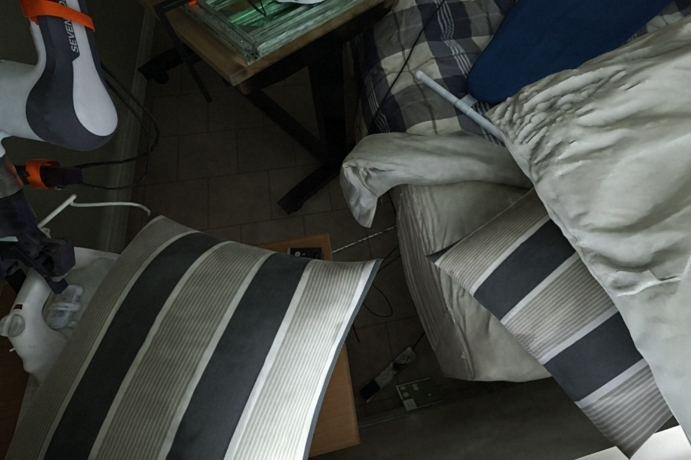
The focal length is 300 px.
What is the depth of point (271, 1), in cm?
74.5
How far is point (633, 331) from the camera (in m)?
0.37
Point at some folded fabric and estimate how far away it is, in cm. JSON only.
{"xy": [467, 162], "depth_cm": 70.8}
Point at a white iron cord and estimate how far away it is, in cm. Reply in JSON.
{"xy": [73, 196], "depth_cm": 49.5}
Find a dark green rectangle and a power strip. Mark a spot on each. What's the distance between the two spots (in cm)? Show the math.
Dark green rectangle: pixel (420, 394), depth ≈ 110.2 cm
Power strip: pixel (390, 375), depth ≈ 114.0 cm
Offset in the image plane ≈ 12.3 cm
Depth offset = 114.0 - 110.2 = 3.8 cm
Straight-line distance = sqrt(offset in the image plane^2 + depth offset^2) = sqrt(12.3^2 + 3.8^2) = 12.9 cm
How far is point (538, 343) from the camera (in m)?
0.50
